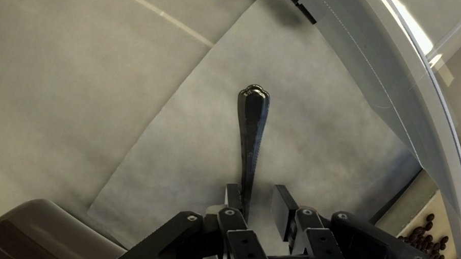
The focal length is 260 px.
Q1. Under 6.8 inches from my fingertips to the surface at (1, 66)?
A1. nope

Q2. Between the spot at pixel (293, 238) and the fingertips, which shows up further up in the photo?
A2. the fingertips

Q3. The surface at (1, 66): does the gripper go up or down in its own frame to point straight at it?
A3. up

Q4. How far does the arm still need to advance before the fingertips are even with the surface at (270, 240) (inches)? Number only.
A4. 0.5

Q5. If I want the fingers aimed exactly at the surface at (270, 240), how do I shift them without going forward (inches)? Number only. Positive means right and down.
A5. (+0.7, +1.8)

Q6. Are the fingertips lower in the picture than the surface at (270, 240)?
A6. nope

